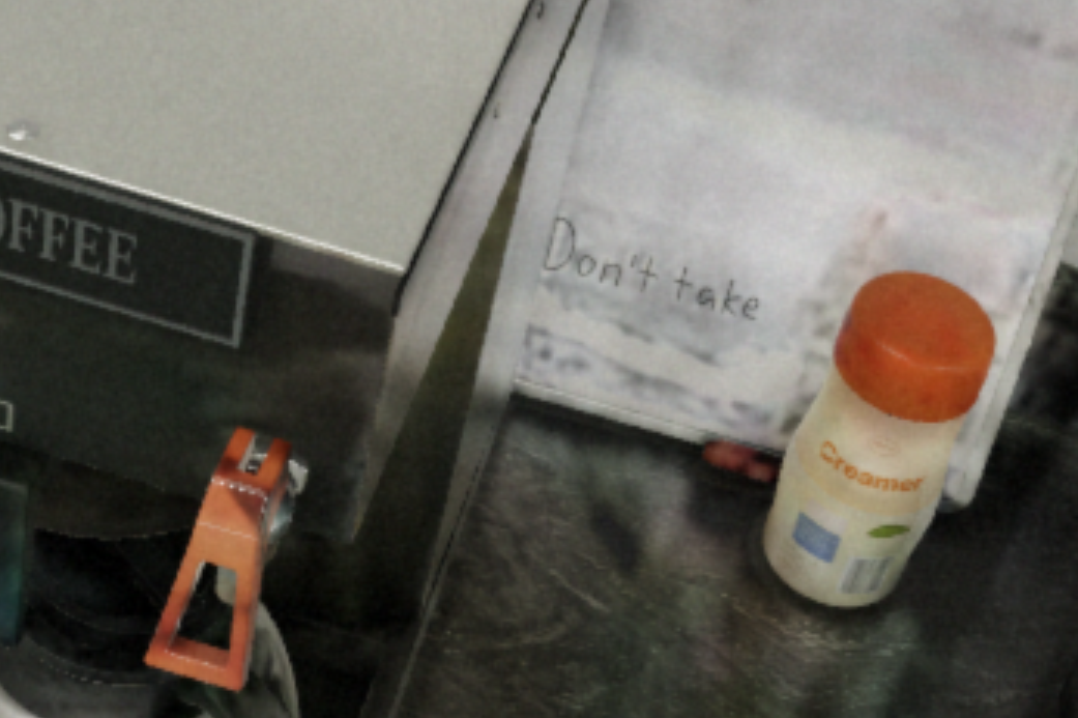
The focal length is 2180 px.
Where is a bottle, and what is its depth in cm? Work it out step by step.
Location: (868, 424)
Edges: (810, 410), (947, 468)
Span in pixels = √((947 - 810)² + (468 - 410)²) = 149 px
Physical span ≈ 7.3 cm
Depth = focal length × physical span / span in pixels = 2180 × 7.3 / 149 = 106.8 cm
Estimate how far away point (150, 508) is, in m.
0.703
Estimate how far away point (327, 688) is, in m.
0.984
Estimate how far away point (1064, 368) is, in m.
1.242
